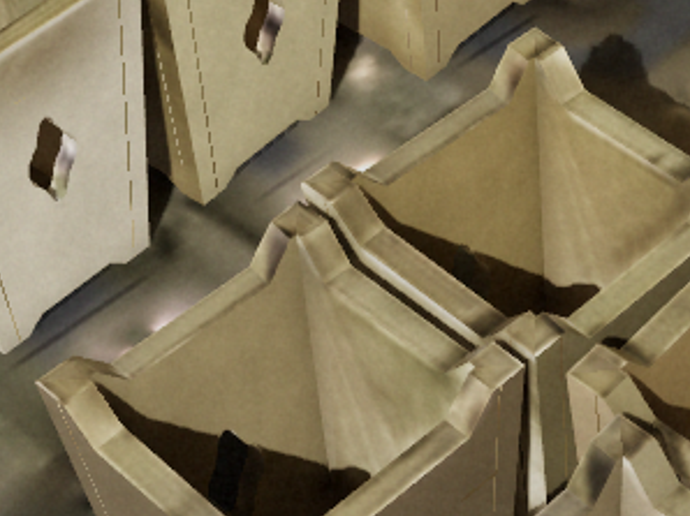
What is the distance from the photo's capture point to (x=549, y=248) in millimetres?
697

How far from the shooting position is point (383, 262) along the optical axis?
620 mm

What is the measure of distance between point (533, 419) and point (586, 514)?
5.3 cm

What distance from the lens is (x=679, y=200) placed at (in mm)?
636

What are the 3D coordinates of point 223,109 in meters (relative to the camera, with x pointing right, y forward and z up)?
(-0.043, 0.801, 0.052)

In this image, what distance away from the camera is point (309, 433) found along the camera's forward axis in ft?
2.150

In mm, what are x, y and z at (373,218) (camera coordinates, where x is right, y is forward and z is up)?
(8, 628, 11)

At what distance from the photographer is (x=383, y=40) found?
86.8cm

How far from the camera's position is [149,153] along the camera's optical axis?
0.829 metres

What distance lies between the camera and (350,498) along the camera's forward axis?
0.562m

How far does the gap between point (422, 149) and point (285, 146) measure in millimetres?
201

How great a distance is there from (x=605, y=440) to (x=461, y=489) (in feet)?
0.150

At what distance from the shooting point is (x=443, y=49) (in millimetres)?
862

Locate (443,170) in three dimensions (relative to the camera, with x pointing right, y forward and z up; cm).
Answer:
(2.8, 65.3, 2.5)

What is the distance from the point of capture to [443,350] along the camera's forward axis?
23.35 inches
